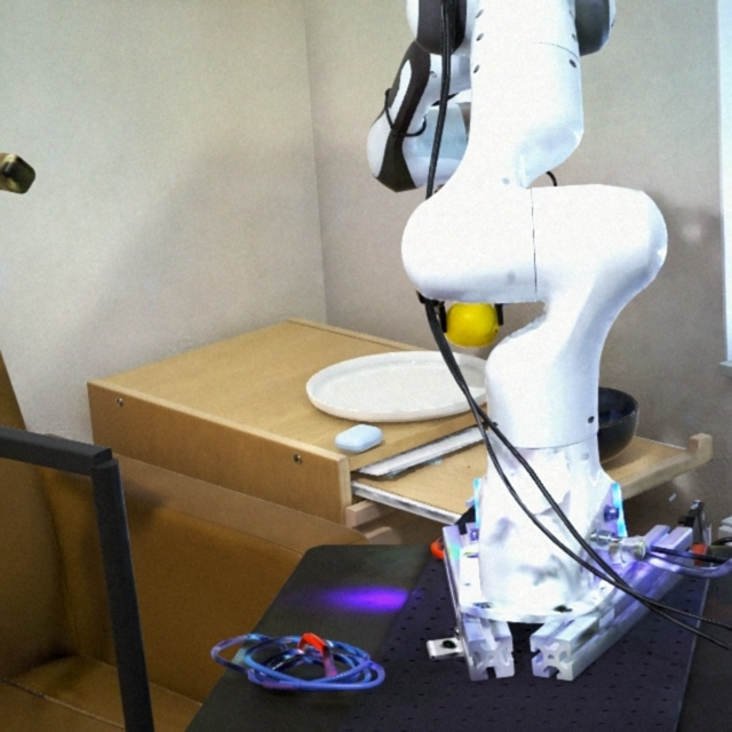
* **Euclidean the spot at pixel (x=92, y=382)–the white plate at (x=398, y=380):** 0.4 meters
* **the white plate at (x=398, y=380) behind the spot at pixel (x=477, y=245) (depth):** 1.0 meters
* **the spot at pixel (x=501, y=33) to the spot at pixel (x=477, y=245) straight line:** 0.2 meters
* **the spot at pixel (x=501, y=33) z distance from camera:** 2.2 meters
